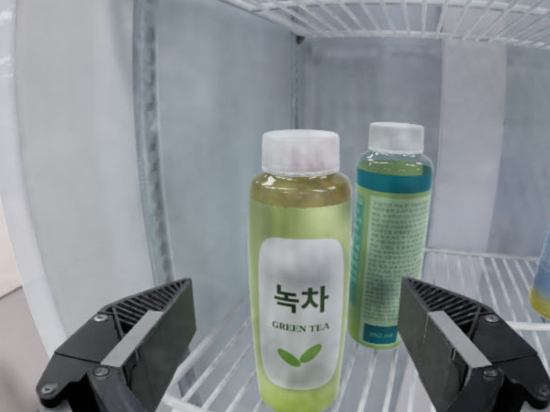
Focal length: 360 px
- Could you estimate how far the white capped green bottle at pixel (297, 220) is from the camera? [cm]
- ~16.5 cm
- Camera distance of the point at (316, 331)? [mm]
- ~184 mm
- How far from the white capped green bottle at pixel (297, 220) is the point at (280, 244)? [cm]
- ~1.5 cm
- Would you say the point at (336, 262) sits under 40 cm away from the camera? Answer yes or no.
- yes
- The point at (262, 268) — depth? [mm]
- ~182 mm
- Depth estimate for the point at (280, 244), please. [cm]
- ~17.1 cm
